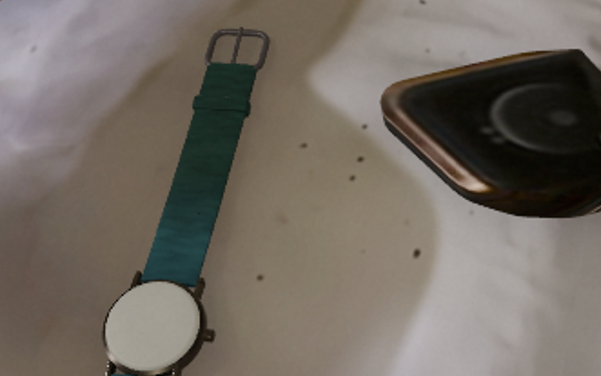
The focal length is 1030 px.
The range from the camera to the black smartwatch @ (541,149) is 233 millimetres.
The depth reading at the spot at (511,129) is 237 millimetres.
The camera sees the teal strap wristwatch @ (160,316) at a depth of 231 millimetres.
